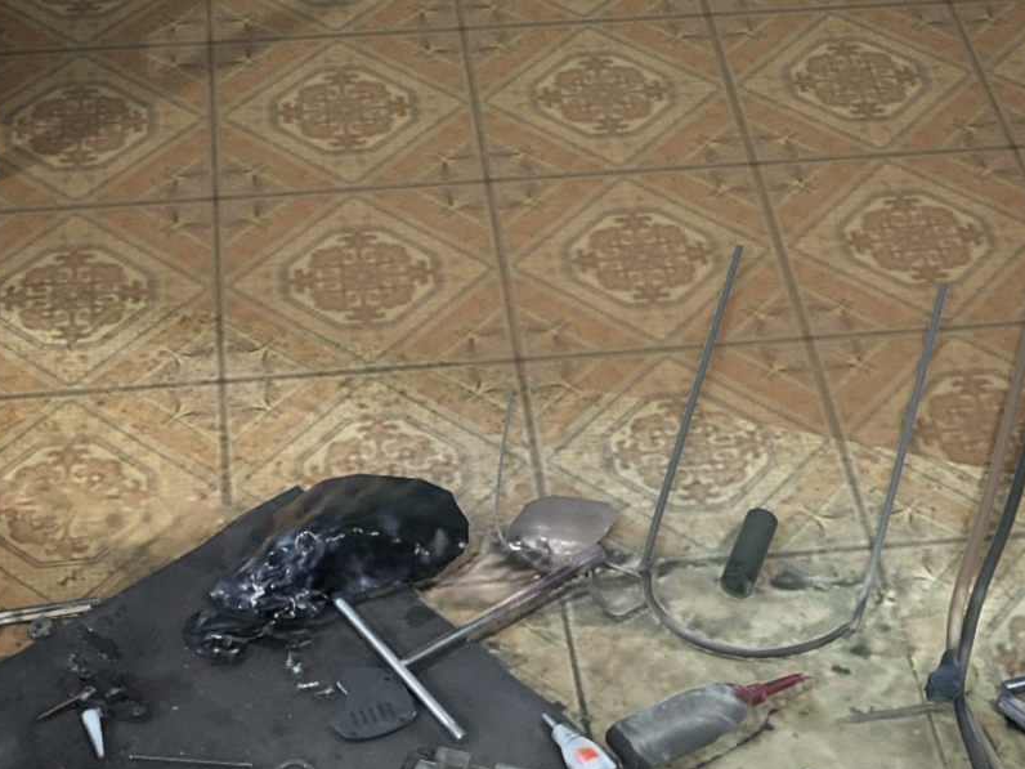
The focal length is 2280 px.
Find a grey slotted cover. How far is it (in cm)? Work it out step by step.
Position in the image: (389, 698)
Endpoints: (345, 703), (414, 707)
Apparent size = √((414 − 345)² + (707 − 703)²) = 69 px
True size ≈ 6.0 cm
Distance = focal length × true size ÷ apparent size = 2280 × 6.0 ÷ 69 = 198.3 cm
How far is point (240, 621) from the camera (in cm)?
203.4
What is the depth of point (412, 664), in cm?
199.9
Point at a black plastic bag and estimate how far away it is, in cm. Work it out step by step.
Position in the image: (330, 518)
Endpoints: (213, 583), (457, 502)
Apparent size = √((457 − 213)² + (583 − 502)²) = 257 px
True size ≈ 24.0 cm
Distance = focal length × true size ÷ apparent size = 2280 × 24.0 ÷ 257 = 212.9 cm
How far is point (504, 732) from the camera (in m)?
1.964
